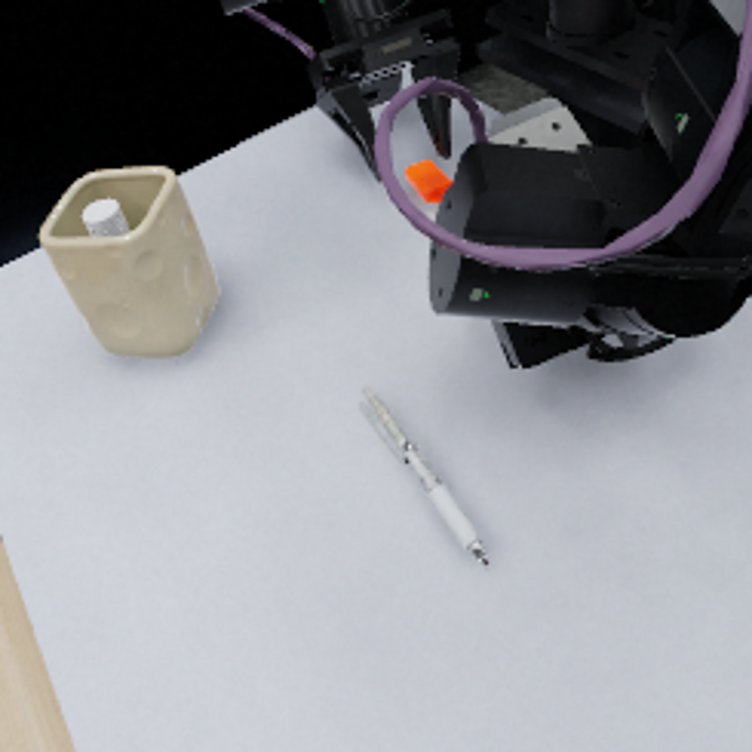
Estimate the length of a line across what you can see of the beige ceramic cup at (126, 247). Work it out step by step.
True span ≈ 14.2 cm
Edge pixels: (89, 172), (181, 355)
Span in the image = √((181 − 89)² + (355 − 172)²) = 205 px
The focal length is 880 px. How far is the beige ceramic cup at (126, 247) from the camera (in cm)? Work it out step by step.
Depth = focal length × true span ÷ span in the image = 880 × 14.2 ÷ 205 = 61.0 cm
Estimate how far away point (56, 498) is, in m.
0.553
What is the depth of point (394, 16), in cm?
61.4
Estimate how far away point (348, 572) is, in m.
0.467
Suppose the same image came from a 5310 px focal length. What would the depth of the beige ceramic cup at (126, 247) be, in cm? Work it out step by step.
Depth = focal length × true span ÷ span in the image = 5310 × 14.2 ÷ 205 = 367.8 cm
